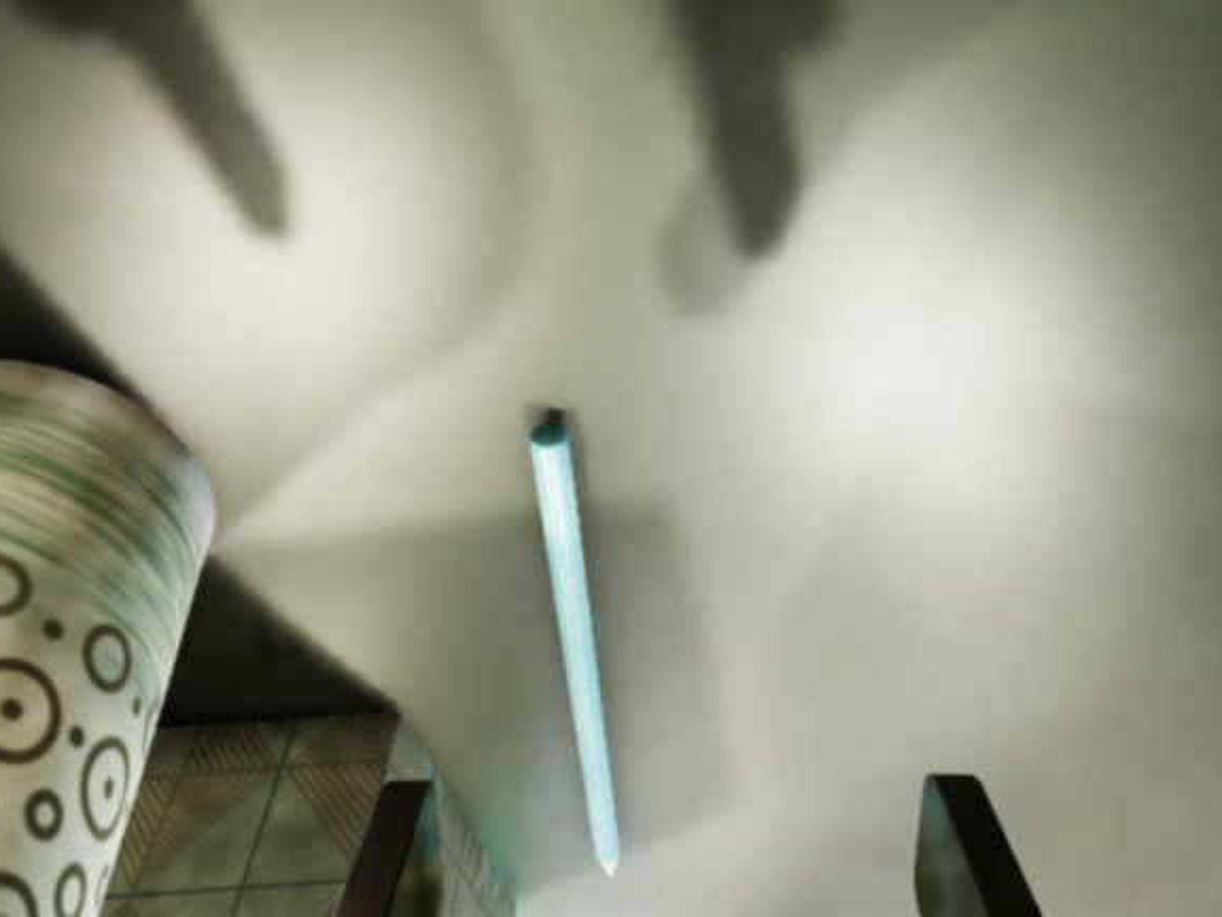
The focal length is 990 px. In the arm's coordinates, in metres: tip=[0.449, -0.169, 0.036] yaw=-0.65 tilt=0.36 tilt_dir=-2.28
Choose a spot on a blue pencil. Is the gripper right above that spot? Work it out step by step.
Blue pencil: at (544, 436)
Going straight down, the gripper lands at: (681, 483)
Error right in the picture ≈ -0.025 m
Error up in the picture ≈ 0.015 m
Picture right, in the arm's axes = (cos(yaw), sin(yaw)) = (cos(-0.65), sin(-0.65)) = (0.796, -0.605)
Picture up, in the arm's axes = (-sin(yaw), cos(yaw)) = (0.605, 0.796)
Move = error right × picture right + error up × picture up = -0.025 × (0.796, -0.605) + 0.015 × (0.605, 0.796) = (-0.011, 0.027) m
Target = tip + move = (0.449, -0.169) + (-0.011, 0.027) = (0.438, -0.142) m
Length of the move = √((-0.011)² + 0.027²) = 0.029 m
Lined up (within 0.02 m)? 0.029 ≥ 0.02, so no
